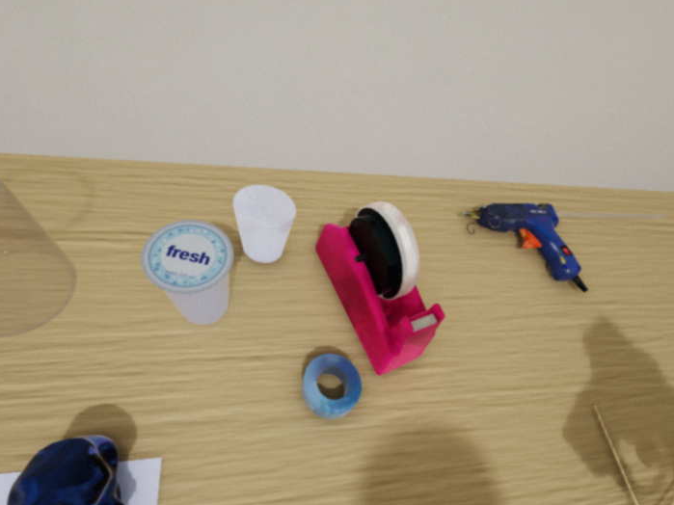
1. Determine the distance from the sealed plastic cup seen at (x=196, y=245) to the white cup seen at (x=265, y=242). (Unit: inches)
3.2
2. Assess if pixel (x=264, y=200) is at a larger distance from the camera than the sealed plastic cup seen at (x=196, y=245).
yep
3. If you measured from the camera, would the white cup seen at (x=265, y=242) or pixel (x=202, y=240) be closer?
pixel (x=202, y=240)
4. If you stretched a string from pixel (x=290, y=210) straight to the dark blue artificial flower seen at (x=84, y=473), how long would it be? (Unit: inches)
10.3
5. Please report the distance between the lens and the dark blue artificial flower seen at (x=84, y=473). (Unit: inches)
8.9
